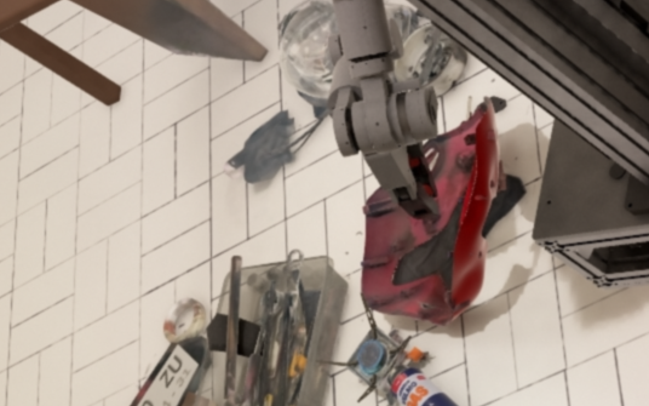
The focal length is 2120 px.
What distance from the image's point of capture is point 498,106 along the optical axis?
3.886m

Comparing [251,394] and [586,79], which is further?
[251,394]

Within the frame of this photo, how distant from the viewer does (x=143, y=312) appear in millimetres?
4338

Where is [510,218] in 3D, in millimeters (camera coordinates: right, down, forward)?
(329, 28, 3745)

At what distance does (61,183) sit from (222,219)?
59.3 cm

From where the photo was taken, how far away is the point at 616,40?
2765mm

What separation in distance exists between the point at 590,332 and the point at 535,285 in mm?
168

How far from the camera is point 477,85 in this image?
395.5cm

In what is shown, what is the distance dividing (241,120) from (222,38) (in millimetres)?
175

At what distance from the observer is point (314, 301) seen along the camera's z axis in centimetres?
397.7

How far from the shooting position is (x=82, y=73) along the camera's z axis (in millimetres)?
4656

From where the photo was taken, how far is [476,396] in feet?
11.856

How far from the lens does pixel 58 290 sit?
14.995ft

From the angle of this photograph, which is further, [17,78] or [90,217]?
[17,78]

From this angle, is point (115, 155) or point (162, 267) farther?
point (115, 155)

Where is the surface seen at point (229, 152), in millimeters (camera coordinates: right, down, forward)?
(-197, -105, 4377)

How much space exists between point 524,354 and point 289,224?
72.7 cm
